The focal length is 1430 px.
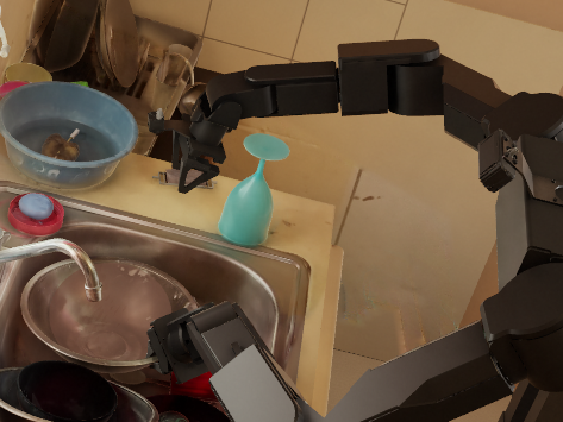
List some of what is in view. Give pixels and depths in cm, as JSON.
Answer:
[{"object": "teal plastic goblet", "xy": [254, 195], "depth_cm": 235.2}, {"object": "blue basin", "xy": [99, 131], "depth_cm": 251.0}, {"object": "plate", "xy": [116, 44], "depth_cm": 297.2}, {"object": "dark cookware", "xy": [62, 41], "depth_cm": 284.5}]

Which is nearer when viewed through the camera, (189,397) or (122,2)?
(189,397)

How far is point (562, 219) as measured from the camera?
1.81 meters

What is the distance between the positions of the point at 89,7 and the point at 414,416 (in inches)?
55.97

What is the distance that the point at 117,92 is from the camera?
2.97 metres

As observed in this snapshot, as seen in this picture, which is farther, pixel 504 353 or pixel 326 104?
pixel 326 104

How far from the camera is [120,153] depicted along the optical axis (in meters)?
2.37

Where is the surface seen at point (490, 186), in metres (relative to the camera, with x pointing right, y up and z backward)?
(0.263, 0.031, -1.800)

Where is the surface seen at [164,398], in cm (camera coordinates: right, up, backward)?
(-18.0, -29.1, -221.0)

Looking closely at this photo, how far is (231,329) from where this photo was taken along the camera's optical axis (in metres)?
1.96

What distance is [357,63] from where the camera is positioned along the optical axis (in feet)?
7.55

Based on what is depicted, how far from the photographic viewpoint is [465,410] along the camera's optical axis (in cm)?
173.9

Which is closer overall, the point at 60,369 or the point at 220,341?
the point at 220,341

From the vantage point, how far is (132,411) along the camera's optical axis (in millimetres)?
2109

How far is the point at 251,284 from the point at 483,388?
70.6 centimetres

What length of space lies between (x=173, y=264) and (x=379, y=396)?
2.359 feet

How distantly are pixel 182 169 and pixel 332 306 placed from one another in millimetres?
337

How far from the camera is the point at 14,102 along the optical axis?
244.2 cm
